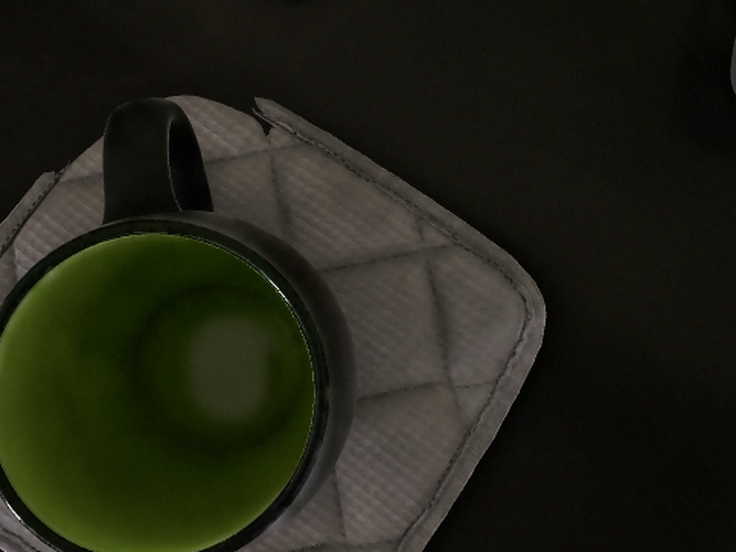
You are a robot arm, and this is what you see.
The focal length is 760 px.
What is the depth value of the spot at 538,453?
30.8 centimeters.
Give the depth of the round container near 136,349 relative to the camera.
28.7 centimeters.
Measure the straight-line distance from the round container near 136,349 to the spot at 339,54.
14.4 centimeters.
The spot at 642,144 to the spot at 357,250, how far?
12.7 centimeters.
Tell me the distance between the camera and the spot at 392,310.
30.0 centimeters.
